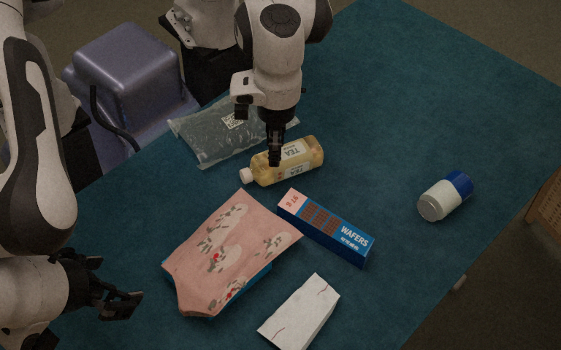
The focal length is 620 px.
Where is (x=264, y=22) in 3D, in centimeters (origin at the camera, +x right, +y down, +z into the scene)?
(-2.7, -25.4, 103.6)

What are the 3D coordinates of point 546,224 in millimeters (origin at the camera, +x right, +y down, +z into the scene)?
(913, 172, 2148)

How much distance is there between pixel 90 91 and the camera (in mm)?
1542

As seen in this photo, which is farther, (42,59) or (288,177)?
(288,177)

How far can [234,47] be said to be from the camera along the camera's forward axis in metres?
1.65

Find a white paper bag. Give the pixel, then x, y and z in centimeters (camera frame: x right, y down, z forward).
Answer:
[304, 311], at (4.4, 25.6, 116.7)

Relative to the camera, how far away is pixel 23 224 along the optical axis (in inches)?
25.88

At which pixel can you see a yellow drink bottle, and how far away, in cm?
(293,165), 134.6 cm

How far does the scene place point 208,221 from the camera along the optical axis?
1.24m

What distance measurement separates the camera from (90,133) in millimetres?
1756

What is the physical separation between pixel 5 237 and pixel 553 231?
1.91 meters

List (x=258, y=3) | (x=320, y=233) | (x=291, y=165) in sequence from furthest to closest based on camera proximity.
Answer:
(x=291, y=165) > (x=320, y=233) > (x=258, y=3)

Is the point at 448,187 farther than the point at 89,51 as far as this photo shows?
No

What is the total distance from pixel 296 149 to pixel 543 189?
112.6 cm

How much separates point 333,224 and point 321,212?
0.121ft

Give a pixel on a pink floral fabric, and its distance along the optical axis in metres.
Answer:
(198,273), 1.138 metres

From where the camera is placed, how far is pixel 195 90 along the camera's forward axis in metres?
1.79

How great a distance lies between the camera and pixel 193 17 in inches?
61.60

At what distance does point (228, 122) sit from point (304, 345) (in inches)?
21.18

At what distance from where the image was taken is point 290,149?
4.450ft
